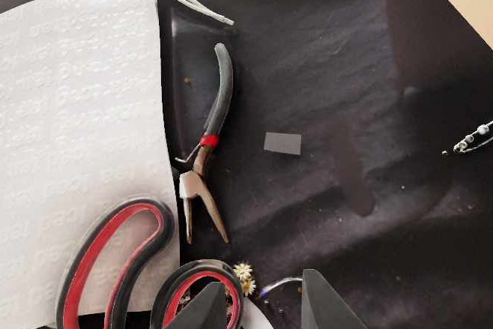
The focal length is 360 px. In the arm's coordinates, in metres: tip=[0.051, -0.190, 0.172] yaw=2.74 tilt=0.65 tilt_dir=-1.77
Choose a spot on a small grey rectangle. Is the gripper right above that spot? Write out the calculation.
Small grey rectangle: pixel (279, 139)
Going straight down, the gripper lands at: (305, 273)
Gap right in the picture ≈ -0.013 m
Gap up in the picture ≈ 0.071 m
Picture right, in the arm's axes = (cos(yaw), sin(yaw)) = (cos(2.74), sin(2.74)) = (-0.920, 0.391)
Picture up, in the arm's axes = (-sin(yaw), cos(yaw)) = (-0.391, -0.920)
Move = gap right × picture right + gap up × picture up = -0.013 × (-0.920, 0.391) + 0.071 × (-0.391, -0.920) = (-0.016, -0.070) m
New position = tip + move = (0.051, -0.190) + (-0.016, -0.070) = (0.035, -0.260) m
Distance to move = √((-0.016)² + (-0.070)²) = 0.072 m
Lined up (within 0.02 m)? 0.072 ≥ 0.02, so no
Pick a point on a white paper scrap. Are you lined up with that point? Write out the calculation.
White paper scrap: pixel (252, 322)
Going straight down, the gripper lands at: (305, 273)
Gap right in the picture ≈ -0.025 m
Gap up in the picture ≈ -0.023 m
Picture right, in the arm's axes = (cos(yaw), sin(yaw)) = (cos(2.74), sin(2.74)) = (-0.920, 0.391)
Picture up, in the arm's axes = (-sin(yaw), cos(yaw)) = (-0.391, -0.920)
Move = gap right × picture right + gap up × picture up = -0.025 × (-0.920, 0.391) + (-0.023) × (-0.391, -0.920) = (0.032, 0.011) m
New position = tip + move = (0.051, -0.190) + (0.032, 0.011) = (0.083, -0.179) m
Distance to move = √(0.032² + 0.011²) = 0.034 m
Lined up (within 0.02 m)? 0.034 ≥ 0.02, so no
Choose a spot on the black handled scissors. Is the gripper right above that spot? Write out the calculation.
Black handled scissors: pixel (65, 303)
Going straight down, the gripper lands at: (305, 273)
Gap right in the picture ≈ -0.115 m
Gap up in the picture ≈ -0.013 m
Picture right, in the arm's axes = (cos(yaw), sin(yaw)) = (cos(2.74), sin(2.74)) = (-0.920, 0.391)
Picture up, in the arm's axes = (-sin(yaw), cos(yaw)) = (-0.391, -0.920)
Move = gap right × picture right + gap up × picture up = -0.115 × (-0.920, 0.391) + (-0.013) × (-0.391, -0.920) = (0.111, -0.033) m
New position = tip + move = (0.051, -0.190) + (0.111, -0.033) = (0.162, -0.223) m
Distance to move = √(0.111² + (-0.033)²) = 0.116 m
Lined up (within 0.02 m)? 0.116 ≥ 0.02, so no
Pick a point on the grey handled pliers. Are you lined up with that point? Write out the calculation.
Grey handled pliers: pixel (188, 189)
Going straight down, the gripper lands at: (305, 273)
Gap right in the picture ≈ -0.062 m
Gap up in the picture ≈ 0.043 m
Picture right, in the arm's axes = (cos(yaw), sin(yaw)) = (cos(2.74), sin(2.74)) = (-0.920, 0.391)
Picture up, in the arm's axes = (-sin(yaw), cos(yaw)) = (-0.391, -0.920)
Move = gap right × picture right + gap up × picture up = -0.062 × (-0.920, 0.391) + 0.043 × (-0.391, -0.920) = (0.040, -0.064) m
New position = tip + move = (0.051, -0.190) + (0.040, -0.064) = (0.091, -0.254) m
Distance to move = √(0.040² + (-0.064)²) = 0.075 m
Lined up (within 0.02 m)? 0.075 ≥ 0.02, so no
